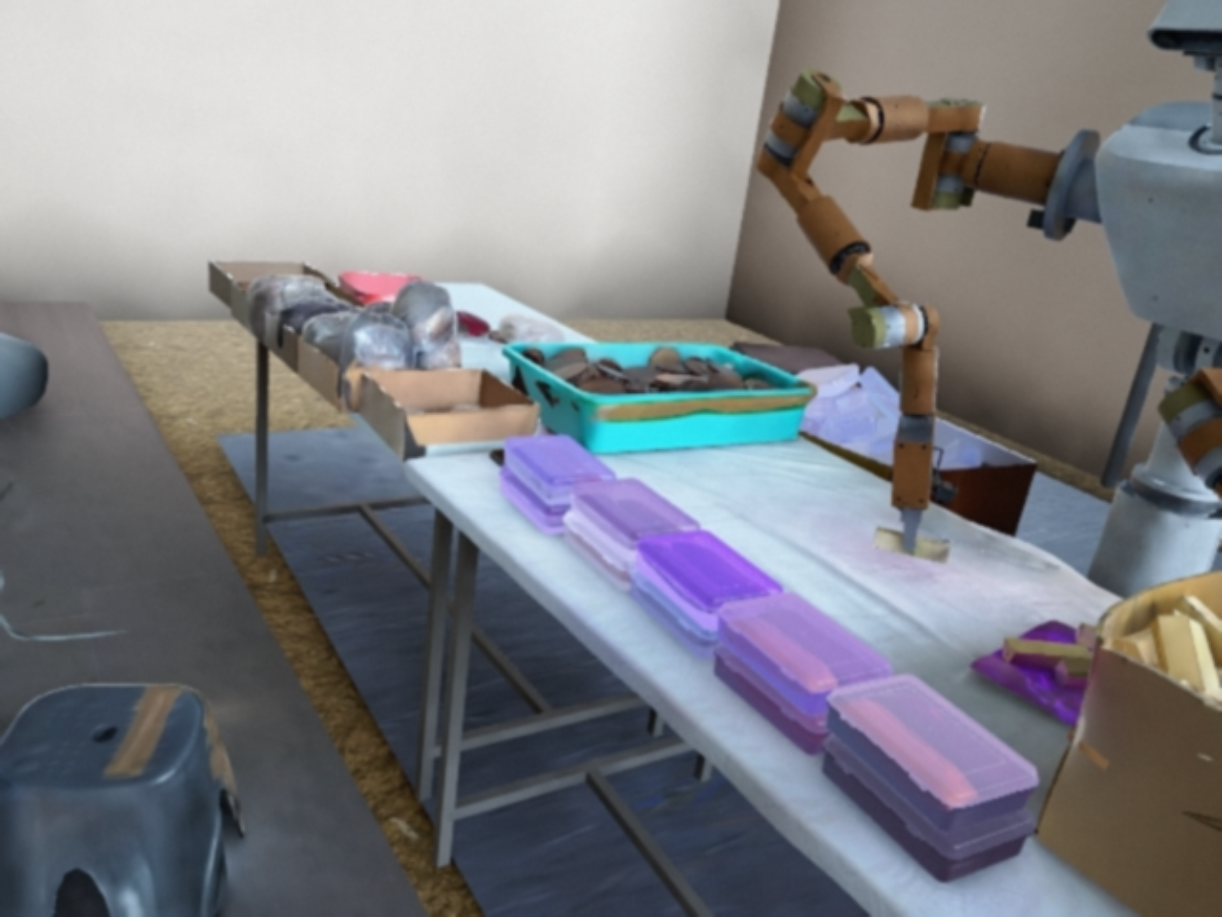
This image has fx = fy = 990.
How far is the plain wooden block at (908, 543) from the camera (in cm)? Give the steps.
Real span ≈ 9.5 cm
Edges: (874, 536), (948, 553)
Apparent span = √((948 − 874)² + (553 − 536)²) = 76 px
Depth = focal length × real span ÷ apparent span = 990 × 9.5 ÷ 76 = 123.8 cm
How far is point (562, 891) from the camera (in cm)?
165.9
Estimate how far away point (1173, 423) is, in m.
1.08
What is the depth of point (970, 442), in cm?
196.0
